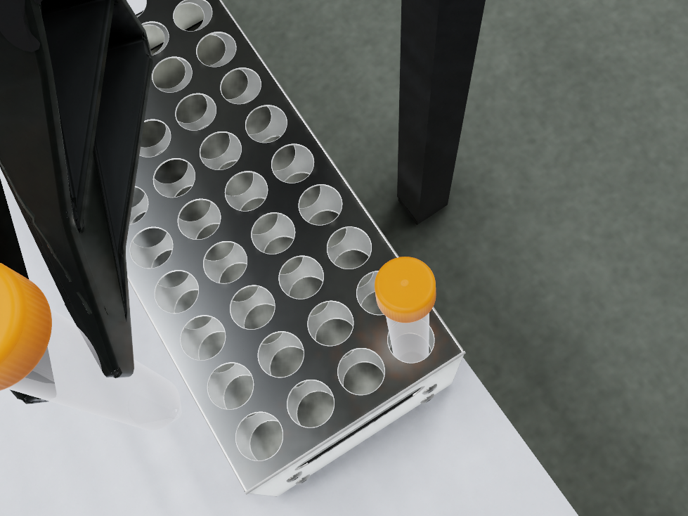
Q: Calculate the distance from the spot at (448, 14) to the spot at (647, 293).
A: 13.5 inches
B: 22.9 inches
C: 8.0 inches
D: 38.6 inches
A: B
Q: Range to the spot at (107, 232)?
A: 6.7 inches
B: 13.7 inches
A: A
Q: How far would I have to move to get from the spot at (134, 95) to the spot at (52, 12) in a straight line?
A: 1.0 inches
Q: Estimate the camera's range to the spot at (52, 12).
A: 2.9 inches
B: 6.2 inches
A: B
